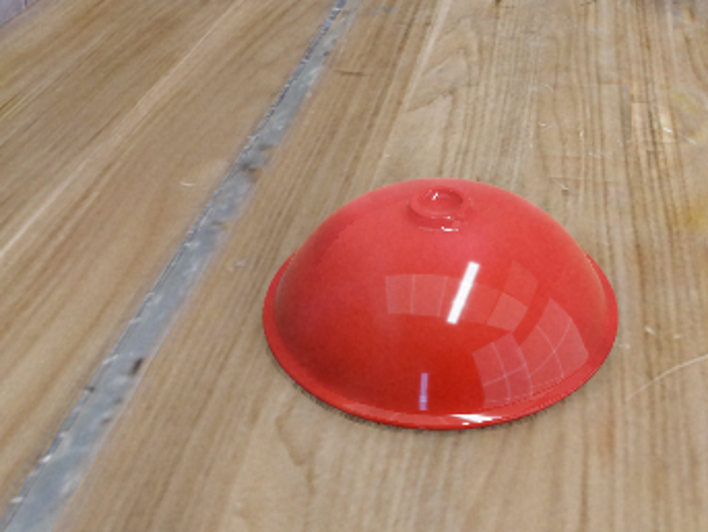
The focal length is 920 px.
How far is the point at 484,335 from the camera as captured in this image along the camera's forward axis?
0.36m

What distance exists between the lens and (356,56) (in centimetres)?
66.6

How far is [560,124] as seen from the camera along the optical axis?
0.57m

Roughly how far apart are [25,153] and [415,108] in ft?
0.80

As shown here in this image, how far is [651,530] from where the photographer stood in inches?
12.59

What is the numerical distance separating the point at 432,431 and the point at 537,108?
29.2 centimetres

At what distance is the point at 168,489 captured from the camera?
350 millimetres

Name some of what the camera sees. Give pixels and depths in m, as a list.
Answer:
- red bowl (401,343): 0.365 m

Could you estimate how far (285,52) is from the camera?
26.66 inches

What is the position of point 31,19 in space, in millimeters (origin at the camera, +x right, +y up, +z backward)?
(-257, 197, -752)

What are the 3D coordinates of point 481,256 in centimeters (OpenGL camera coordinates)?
(5.3, 0.4, -37.7)

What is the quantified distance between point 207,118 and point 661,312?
319mm

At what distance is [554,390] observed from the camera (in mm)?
372

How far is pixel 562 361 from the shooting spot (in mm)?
375

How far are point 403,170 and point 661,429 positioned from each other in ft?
0.76
